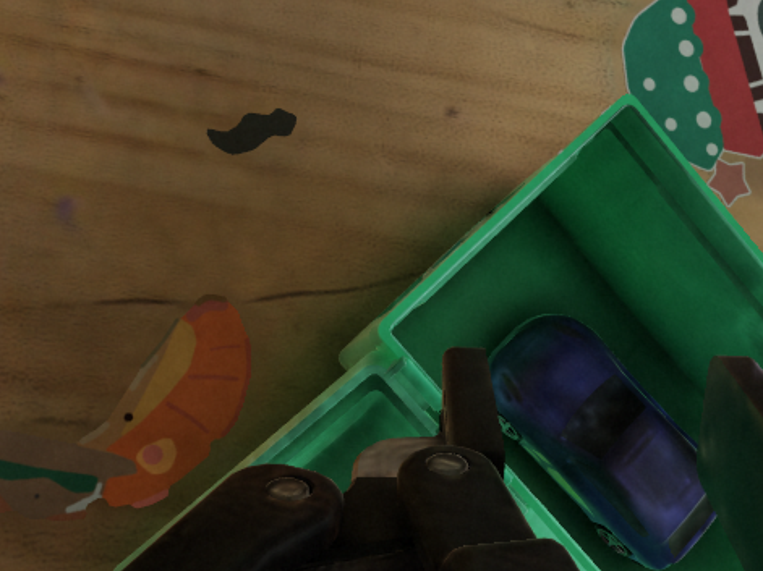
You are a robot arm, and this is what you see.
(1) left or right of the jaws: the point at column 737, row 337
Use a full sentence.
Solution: To line up with the point at column 737, row 337, the gripper must shift right.
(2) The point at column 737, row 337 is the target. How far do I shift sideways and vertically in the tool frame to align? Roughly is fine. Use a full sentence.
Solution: It's 5 cm right and 2 cm down in the gripper's frame.
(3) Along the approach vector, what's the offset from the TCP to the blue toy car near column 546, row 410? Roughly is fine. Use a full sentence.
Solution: The approach-axis offset between the TCP and the blue toy car near column 546, row 410 is 7 cm.
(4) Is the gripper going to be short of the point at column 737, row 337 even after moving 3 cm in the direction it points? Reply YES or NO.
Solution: YES
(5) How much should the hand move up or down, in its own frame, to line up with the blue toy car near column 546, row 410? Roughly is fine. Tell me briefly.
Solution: The gripper should go 4 cm down.
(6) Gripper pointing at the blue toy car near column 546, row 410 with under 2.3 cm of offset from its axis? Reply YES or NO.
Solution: NO
